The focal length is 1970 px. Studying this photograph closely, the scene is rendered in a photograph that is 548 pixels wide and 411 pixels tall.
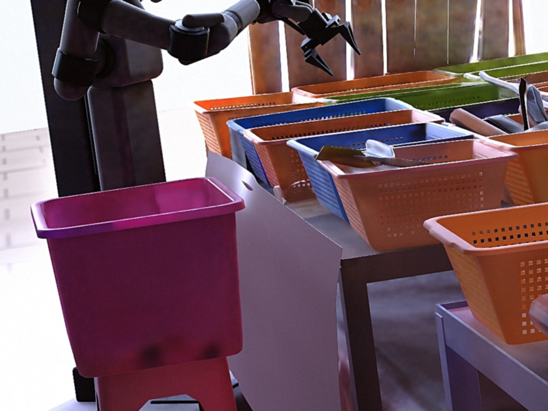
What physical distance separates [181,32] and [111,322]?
0.753 m

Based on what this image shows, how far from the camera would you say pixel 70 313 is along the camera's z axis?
12.457ft

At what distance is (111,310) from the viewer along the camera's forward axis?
3794mm

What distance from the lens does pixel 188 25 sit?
425.6 centimetres

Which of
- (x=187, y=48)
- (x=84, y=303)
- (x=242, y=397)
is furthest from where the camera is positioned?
(x=242, y=397)

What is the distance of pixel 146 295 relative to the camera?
12.468 ft

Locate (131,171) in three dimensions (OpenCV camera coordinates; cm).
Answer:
(-32.5, -7.8, 449.5)

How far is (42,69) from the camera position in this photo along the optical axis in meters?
4.582

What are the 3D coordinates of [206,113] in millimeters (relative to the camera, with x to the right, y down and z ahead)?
(-156, -213, 4582)

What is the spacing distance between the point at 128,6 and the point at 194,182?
412 millimetres

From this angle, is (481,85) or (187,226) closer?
(187,226)

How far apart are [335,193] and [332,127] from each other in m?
0.608

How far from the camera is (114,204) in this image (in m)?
4.269

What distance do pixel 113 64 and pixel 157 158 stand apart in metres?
0.279

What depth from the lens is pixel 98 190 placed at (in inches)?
180.43

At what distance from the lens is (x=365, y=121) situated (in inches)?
159.21

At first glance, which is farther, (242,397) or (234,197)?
(242,397)

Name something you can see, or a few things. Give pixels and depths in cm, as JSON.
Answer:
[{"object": "pink plastic bin", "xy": [127, 291], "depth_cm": 379.3}]
